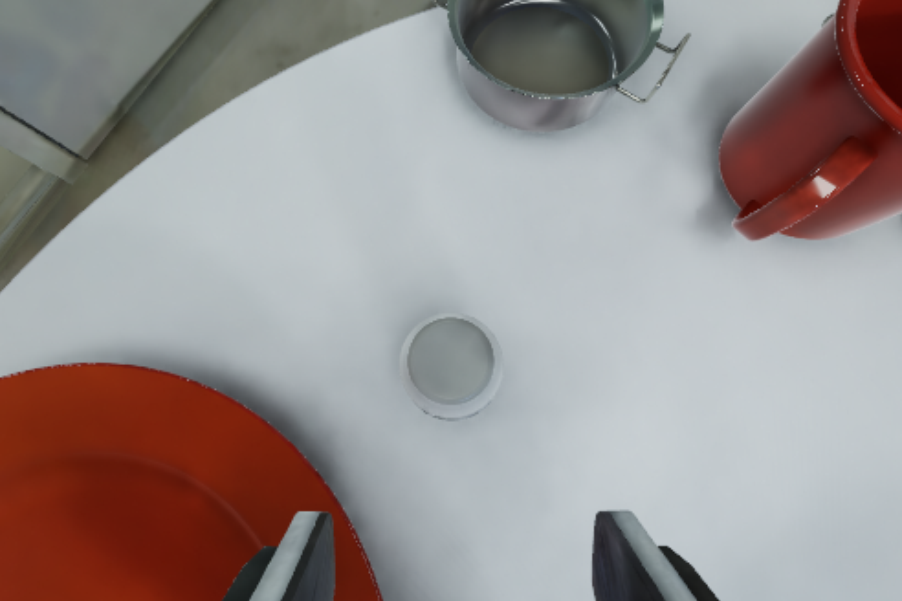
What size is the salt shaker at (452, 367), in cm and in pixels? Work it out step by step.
True size ≈ 3.5 cm
Endpoints: (400, 367), (503, 367)
Size in pixels = 503 - 400 = 103 px
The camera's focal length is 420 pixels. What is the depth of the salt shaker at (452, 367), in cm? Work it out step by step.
Depth = focal length * true size / size in pixels = 420 * 3.5 / 103 = 14.3 cm
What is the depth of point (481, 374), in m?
0.131
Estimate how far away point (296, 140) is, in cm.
23.2
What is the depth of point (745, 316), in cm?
20.3
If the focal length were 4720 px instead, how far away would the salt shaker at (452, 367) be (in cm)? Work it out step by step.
Depth = focal length * true size / size in pixels = 4720 * 3.5 / 103 = 160.4 cm
